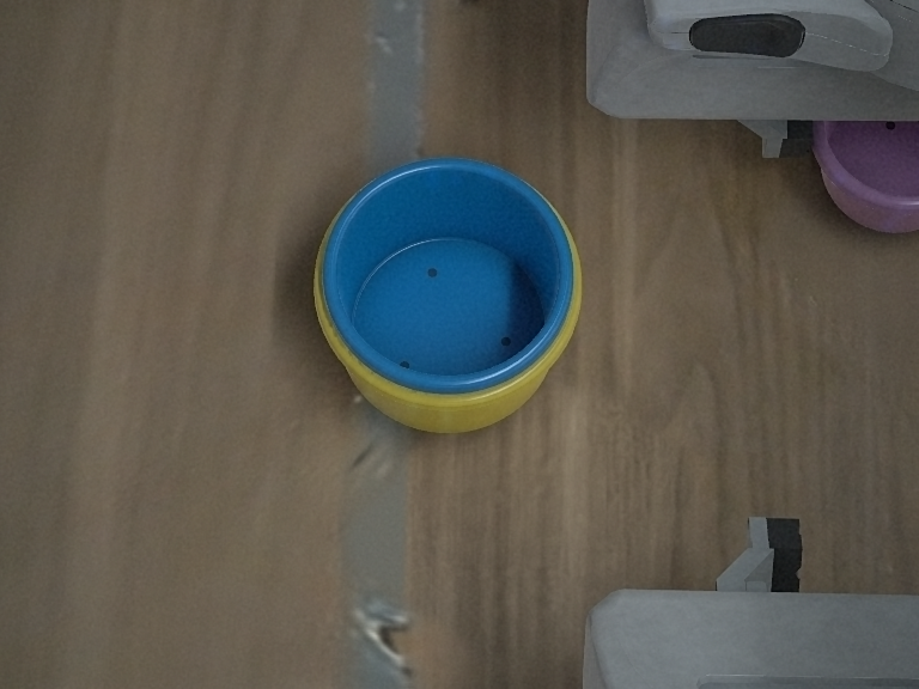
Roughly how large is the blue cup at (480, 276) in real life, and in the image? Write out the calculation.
Actual size ≈ 7.6 cm
Opposite edges: (322, 276), (573, 276)
Size in pixels = 573 − 322 = 251 px
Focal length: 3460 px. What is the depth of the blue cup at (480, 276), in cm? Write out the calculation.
Depth = focal length × actual size / size in pixels = 3460 × 7.6 / 251 = 104.8 cm
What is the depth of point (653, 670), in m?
0.911
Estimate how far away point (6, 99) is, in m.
1.120
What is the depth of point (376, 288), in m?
1.090
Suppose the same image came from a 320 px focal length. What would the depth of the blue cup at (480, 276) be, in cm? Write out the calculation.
Depth = focal length × actual size / size in pixels = 320 × 7.6 / 251 = 9.7 cm
